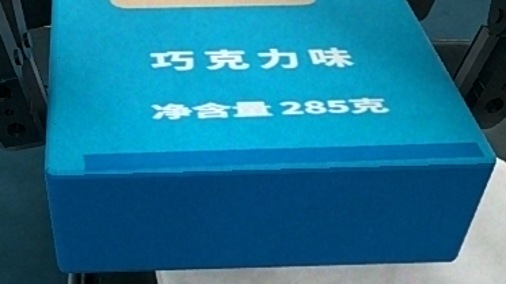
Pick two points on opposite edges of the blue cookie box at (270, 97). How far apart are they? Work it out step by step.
Actual size ≈ 14.2 cm
Endpoints: (47, 102), (459, 93)
Apparent size = √((459 - 47)² + (102 - 93)²) = 412 px
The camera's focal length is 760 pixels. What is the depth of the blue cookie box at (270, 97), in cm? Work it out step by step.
Depth = focal length · actual size / apparent size = 760 · 14.2 / 412 = 26.2 cm
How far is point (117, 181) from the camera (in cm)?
23.6
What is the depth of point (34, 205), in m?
0.397
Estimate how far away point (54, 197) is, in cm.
24.0
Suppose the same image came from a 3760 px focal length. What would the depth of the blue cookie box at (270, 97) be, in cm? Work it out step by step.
Depth = focal length · actual size / apparent size = 3760 · 14.2 / 412 = 129.6 cm
